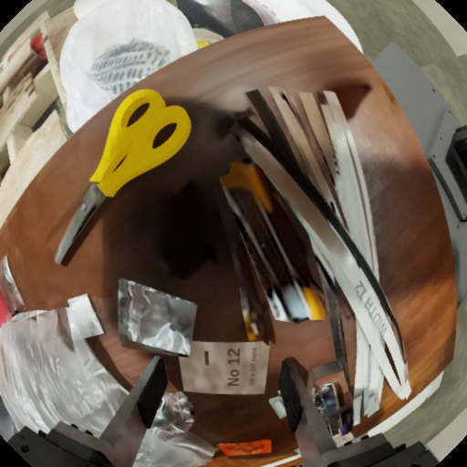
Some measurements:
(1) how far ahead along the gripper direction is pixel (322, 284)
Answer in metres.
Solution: 0.006 metres.
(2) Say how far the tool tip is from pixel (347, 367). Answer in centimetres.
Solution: 9.6 centimetres.
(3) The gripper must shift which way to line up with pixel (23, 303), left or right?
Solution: Left.
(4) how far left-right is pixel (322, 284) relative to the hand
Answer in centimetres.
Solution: Right: 6.1 centimetres.
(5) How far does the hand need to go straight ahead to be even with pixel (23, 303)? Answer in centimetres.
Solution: 0.7 centimetres.
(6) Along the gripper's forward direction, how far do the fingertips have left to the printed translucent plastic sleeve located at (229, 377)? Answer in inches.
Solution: 0.2 inches.
